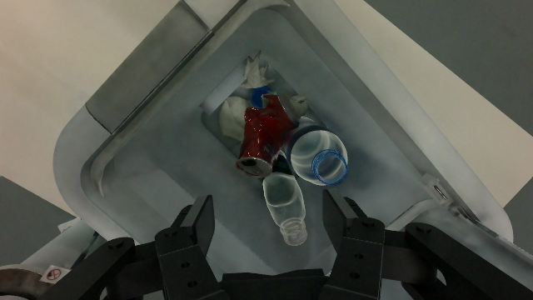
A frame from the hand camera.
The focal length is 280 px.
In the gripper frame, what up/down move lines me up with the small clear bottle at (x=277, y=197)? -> down by 81 mm
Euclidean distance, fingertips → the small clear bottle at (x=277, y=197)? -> 223 mm
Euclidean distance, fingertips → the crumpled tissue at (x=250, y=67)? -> 256 mm
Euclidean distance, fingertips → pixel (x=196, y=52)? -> 93 mm
